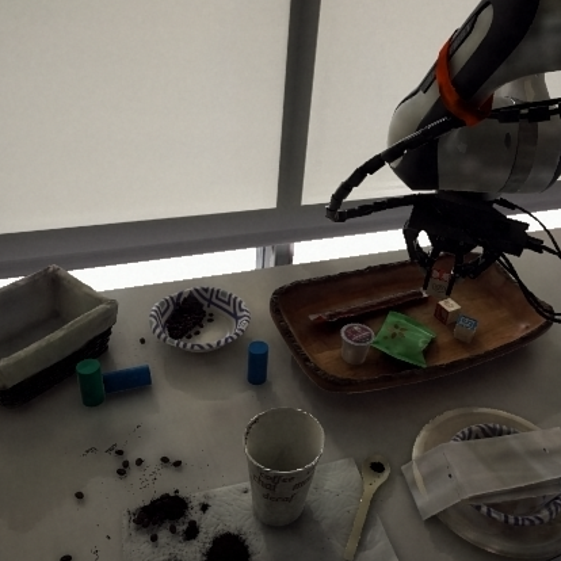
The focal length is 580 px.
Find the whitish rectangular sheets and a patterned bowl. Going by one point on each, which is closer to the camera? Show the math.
Whitish rectangular sheets: at (484, 460), depth: about 72.1 cm
Patterned bowl: at (226, 321), depth: about 93.4 cm
Compare the depths: 72.1 < 93.4
Closer to the camera: whitish rectangular sheets
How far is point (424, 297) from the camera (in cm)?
103.7
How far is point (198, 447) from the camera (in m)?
0.73
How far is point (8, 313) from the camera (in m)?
0.82
